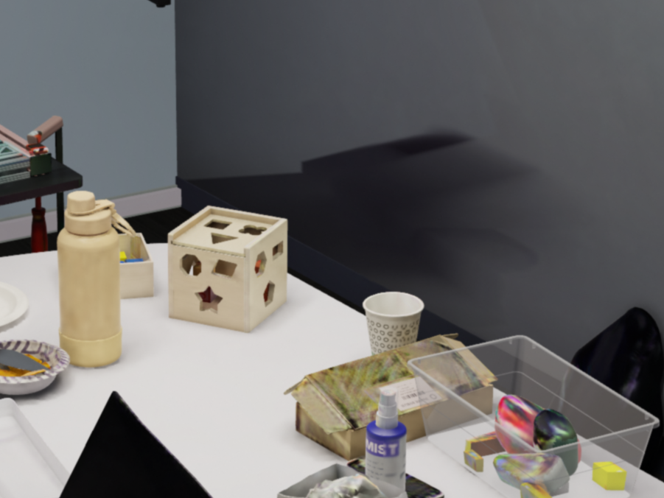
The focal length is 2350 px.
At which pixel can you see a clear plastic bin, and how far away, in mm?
(452,420), 3181 mm

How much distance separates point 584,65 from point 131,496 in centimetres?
218.4

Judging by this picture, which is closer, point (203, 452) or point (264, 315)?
point (203, 452)

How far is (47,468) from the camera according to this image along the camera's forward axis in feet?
10.265

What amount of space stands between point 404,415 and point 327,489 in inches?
17.02

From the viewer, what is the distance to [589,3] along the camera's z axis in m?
4.692

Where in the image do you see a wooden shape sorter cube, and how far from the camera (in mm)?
[233, 237], 3632 mm

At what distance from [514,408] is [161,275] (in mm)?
825

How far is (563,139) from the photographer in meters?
4.849

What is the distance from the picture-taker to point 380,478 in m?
2.995

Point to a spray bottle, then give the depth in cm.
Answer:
[380, 431], 297.9 cm

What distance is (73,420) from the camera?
331.5 centimetres

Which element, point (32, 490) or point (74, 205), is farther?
point (74, 205)

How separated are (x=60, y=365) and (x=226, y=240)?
437 mm

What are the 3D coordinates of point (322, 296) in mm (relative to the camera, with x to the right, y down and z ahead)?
(-15, 76, 3751)

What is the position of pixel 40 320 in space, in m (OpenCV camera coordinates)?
(-0.452, 0.110, 3.644)

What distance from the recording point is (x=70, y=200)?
11.174ft

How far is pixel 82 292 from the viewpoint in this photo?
3432 mm

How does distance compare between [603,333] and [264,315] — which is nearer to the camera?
[264,315]

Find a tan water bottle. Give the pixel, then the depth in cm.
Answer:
[94, 275], 342.3 cm

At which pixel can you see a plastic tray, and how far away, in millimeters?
[16, 483], 3090 millimeters

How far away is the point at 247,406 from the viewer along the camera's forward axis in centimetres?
336.7
